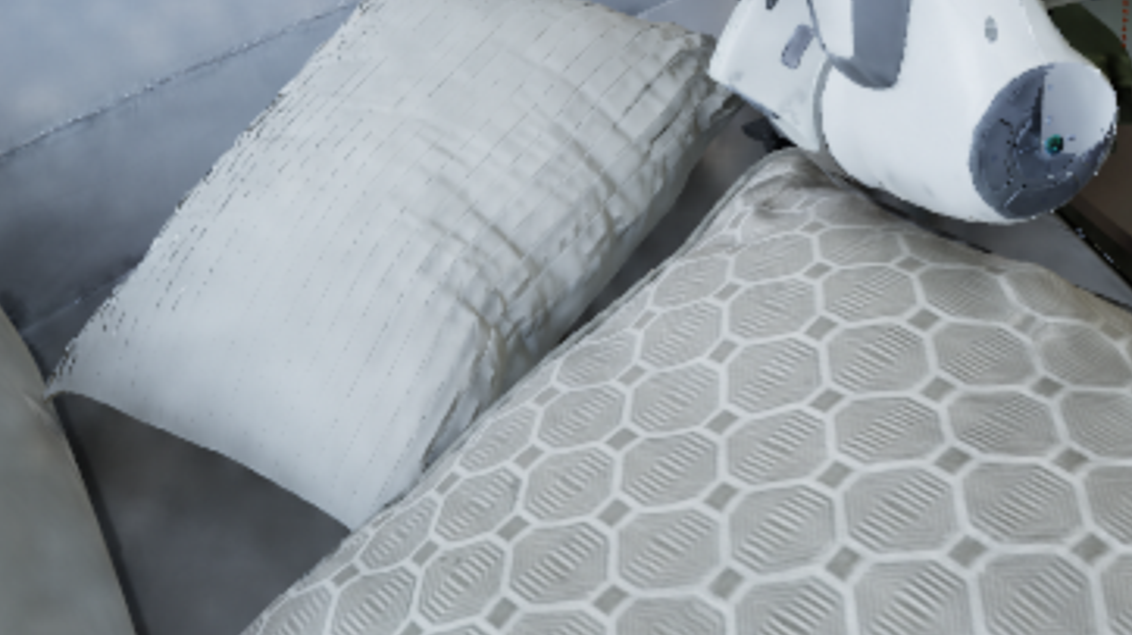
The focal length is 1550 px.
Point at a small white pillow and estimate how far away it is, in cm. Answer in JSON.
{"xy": [383, 267], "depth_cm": 84.3}
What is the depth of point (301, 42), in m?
1.099
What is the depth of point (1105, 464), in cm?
63.3
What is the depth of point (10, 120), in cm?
108.1
